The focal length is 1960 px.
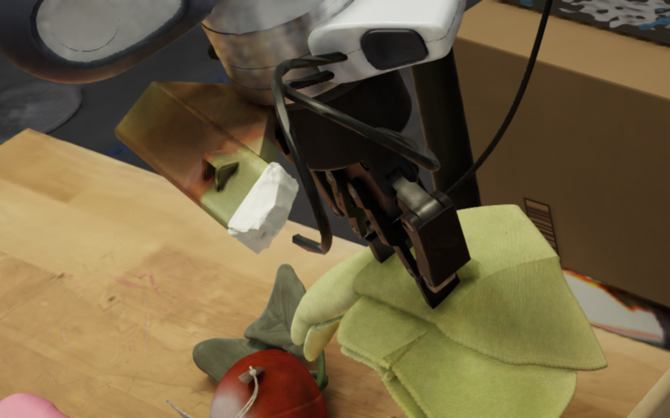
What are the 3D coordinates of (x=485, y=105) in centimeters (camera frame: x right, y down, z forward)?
(15.0, -10.4, 196.4)

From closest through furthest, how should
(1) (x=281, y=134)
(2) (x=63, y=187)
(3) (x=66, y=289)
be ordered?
(1) (x=281, y=134) → (3) (x=66, y=289) → (2) (x=63, y=187)

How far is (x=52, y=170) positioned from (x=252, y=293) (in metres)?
0.309

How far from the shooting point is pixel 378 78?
100.4 centimetres

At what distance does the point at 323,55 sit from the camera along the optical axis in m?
0.952

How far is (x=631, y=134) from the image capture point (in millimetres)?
1819

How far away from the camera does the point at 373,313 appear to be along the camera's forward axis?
111.3 cm

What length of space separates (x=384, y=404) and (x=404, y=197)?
35.4 centimetres

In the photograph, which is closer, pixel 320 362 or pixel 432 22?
pixel 432 22

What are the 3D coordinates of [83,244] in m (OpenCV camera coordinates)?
(-0.206, 0.029, 1.607)

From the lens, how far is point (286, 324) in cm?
137.4

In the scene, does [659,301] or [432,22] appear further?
[659,301]

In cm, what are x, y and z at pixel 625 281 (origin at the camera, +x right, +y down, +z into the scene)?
(28.6, 7.1, 193.7)

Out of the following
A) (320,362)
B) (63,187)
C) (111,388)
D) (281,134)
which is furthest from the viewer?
(63,187)

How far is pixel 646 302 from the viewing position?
76.66 inches

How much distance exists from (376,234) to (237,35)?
0.649 ft

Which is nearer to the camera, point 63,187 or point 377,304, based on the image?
point 377,304

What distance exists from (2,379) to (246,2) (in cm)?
60.1

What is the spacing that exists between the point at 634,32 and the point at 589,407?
25.40 inches

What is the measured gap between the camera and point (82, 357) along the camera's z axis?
1.471 meters

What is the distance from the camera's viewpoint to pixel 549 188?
195.4cm

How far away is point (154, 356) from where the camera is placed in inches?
57.18

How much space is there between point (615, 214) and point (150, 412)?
65.7 cm
